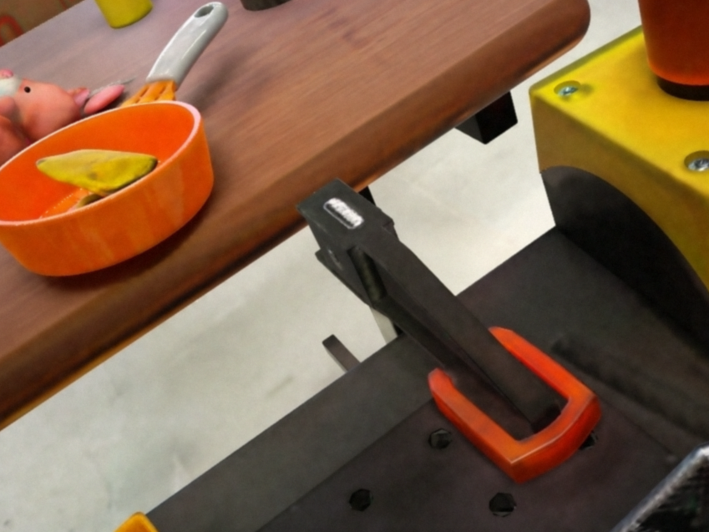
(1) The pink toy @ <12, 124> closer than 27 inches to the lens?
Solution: yes
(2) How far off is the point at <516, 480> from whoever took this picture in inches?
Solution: around 7.4 inches
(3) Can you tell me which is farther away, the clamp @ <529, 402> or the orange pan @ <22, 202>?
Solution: the orange pan
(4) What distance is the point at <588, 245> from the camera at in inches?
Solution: around 9.8 inches
